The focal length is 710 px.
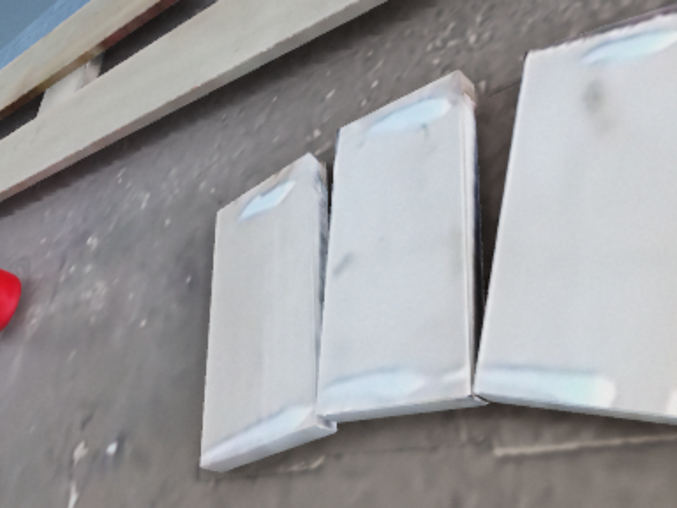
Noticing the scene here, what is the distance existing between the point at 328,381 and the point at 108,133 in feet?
1.109

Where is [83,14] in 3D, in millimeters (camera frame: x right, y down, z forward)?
(-253, -238, 713)

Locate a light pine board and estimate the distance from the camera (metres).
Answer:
[143,85], 0.547 metres

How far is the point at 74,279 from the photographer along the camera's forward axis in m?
0.561

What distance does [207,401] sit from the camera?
0.363 m

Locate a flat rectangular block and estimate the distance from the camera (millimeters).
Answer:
(268, 383), 337 millimeters

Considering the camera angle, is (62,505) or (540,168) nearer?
(540,168)

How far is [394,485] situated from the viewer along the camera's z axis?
28.7cm

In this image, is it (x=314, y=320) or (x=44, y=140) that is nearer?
(x=314, y=320)

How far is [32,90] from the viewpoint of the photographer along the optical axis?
2.425 feet

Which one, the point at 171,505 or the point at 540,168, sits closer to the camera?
the point at 540,168

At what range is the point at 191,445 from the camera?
385mm

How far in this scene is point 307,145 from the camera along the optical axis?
1.369ft

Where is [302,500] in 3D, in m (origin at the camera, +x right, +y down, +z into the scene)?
(-0.016, 0.110, 0.317)

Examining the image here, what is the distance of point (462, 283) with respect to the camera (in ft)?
0.923

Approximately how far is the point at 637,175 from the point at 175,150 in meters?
0.364

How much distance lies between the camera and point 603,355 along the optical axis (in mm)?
231

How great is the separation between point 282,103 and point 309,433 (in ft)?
0.738

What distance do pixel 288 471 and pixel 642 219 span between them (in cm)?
19.3
